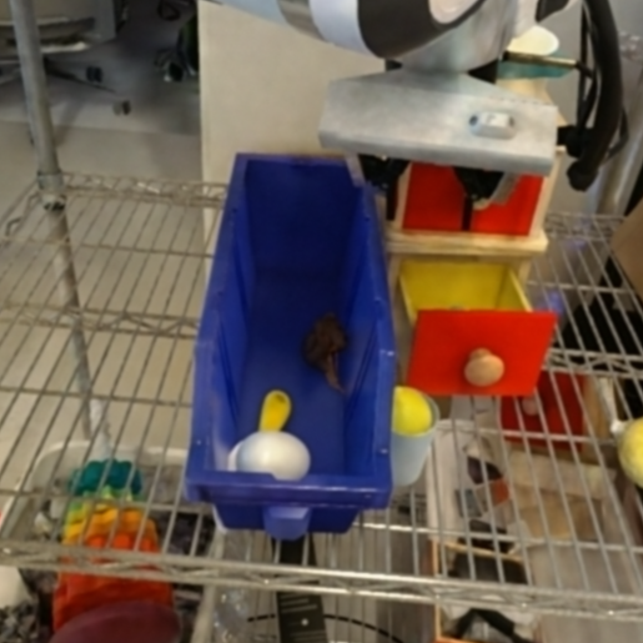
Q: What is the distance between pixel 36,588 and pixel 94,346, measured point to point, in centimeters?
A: Looks like 81.1 cm.
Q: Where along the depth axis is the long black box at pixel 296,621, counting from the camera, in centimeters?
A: Looks like 99.3 cm.
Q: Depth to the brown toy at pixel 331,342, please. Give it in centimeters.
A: Maybe 67.7 cm.
